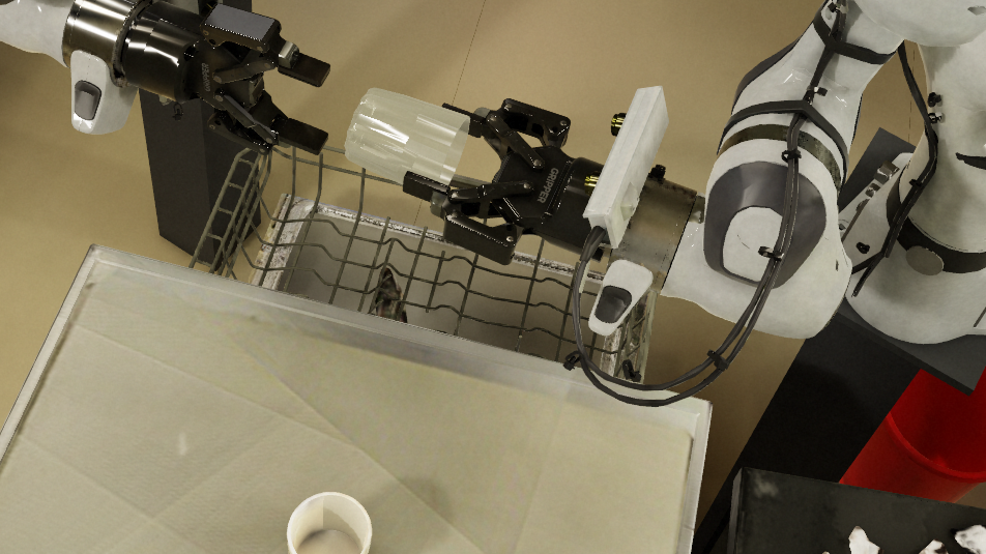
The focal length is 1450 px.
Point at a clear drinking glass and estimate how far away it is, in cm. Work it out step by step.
Position in the image: (373, 142)
Opposite edges: (392, 179), (418, 99)
Size in the image = sqrt((418 - 392)^2 + (179 - 99)^2) = 84 px
Actual size: about 6.8 cm
Depth = focal length * actual size / size in the image = 1450 * 6.8 / 84 = 117.4 cm
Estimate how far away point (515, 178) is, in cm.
115.9
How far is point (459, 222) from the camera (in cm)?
112.5
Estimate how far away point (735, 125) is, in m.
1.10
